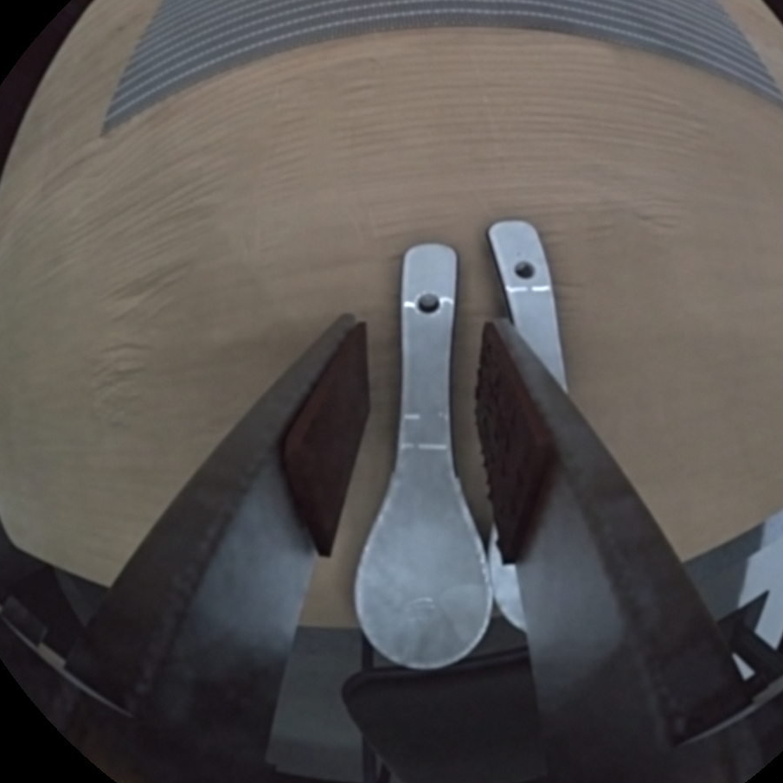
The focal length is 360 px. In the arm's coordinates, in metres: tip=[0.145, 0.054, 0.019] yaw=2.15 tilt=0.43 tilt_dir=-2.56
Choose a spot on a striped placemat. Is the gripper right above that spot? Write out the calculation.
Striped placemat: pixel (333, 2)
Going straight down, the gripper lands at: (423, 367)
Offset right in the image ≈ -0.053 m
Offset up in the image ≈ 0.183 m
Image right, in the arm's axes = (cos(yaw), sin(yaw)) = (cos(2.15), sin(2.15)) = (-0.547, 0.837)
Image up, in the arm's axes = (-sin(yaw), cos(yaw)) = (-0.837, -0.547)
Move = offset right × image right + offset up × image up = -0.053 × (-0.547, 0.837) + 0.183 × (-0.837, -0.547) = (-0.124, -0.144) m
Goal = tip + move = (0.145, 0.054) + (-0.124, -0.144) = (0.021, -0.090) m
Distance to move = √((-0.124)² + (-0.144)²) = 0.190 m
Lined up (within 0.02 m)? 0.190 ≥ 0.02, so no
